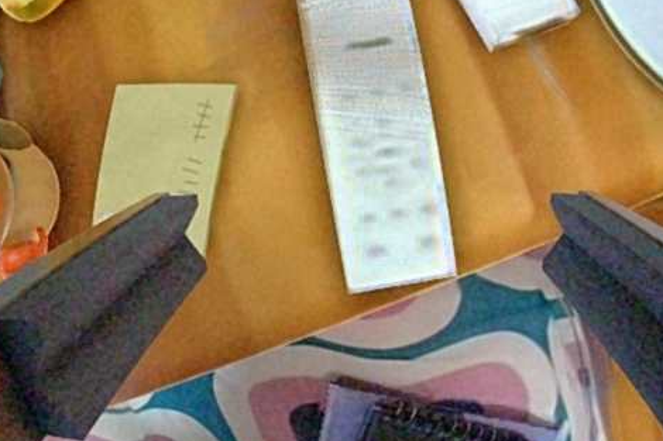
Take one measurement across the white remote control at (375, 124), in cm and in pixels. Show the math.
Physical size ≈ 4.3 cm
Endpoints: (320, 134), (431, 114)
Apparent size = √((431 − 320)² + (134 − 114)²) = 113 px
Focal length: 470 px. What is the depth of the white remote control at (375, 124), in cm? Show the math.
Depth = focal length × physical size / apparent size = 470 × 4.3 / 113 = 17.9 cm
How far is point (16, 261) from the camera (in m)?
0.168
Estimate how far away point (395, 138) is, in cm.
17.1
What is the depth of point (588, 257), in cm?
9.1
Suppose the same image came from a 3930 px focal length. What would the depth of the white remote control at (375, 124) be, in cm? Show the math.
Depth = focal length × physical size / apparent size = 3930 × 4.3 / 113 = 149.5 cm
